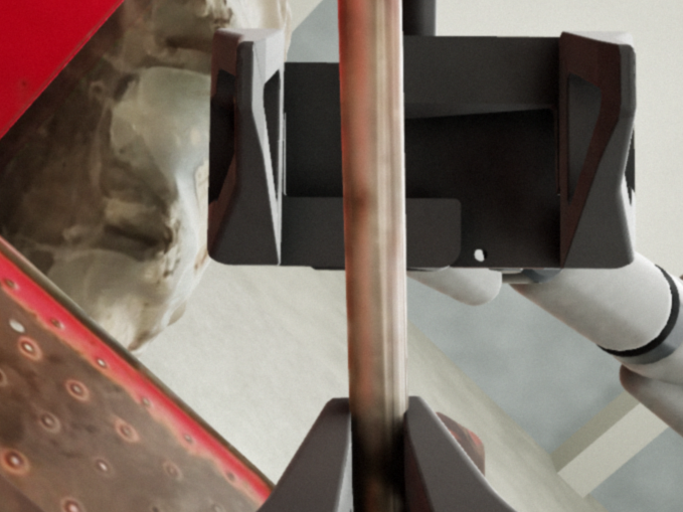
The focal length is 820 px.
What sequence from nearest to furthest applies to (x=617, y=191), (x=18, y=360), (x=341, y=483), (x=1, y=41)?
1. (x=341, y=483)
2. (x=617, y=191)
3. (x=18, y=360)
4. (x=1, y=41)

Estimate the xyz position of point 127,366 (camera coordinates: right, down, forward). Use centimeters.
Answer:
(-15.5, 8.0, 60.0)

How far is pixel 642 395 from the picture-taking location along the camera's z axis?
546 millimetres

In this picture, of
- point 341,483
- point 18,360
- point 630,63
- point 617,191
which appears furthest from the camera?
point 18,360

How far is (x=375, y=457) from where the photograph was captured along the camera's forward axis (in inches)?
4.21

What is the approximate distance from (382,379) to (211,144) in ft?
0.474

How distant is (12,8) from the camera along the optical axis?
580 mm

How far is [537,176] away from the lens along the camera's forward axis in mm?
255

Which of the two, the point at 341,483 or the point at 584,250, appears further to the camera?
the point at 584,250

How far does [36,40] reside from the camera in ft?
1.917

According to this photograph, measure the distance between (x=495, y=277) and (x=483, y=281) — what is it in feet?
0.035

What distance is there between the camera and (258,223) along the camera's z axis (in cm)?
20.9

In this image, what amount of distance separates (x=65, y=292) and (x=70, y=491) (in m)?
0.342

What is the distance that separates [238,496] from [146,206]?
286 mm

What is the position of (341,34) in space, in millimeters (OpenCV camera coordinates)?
(0, -27, 101)

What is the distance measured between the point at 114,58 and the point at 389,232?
0.648m

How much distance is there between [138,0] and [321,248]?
528 mm

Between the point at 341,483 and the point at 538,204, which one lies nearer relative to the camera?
the point at 341,483

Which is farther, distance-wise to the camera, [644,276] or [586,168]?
[644,276]

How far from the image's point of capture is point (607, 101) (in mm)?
170

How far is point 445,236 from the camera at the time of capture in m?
0.234

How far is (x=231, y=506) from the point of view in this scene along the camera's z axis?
0.570m

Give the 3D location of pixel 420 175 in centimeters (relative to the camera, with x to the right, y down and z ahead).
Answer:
(2.5, -2.5, 25.8)
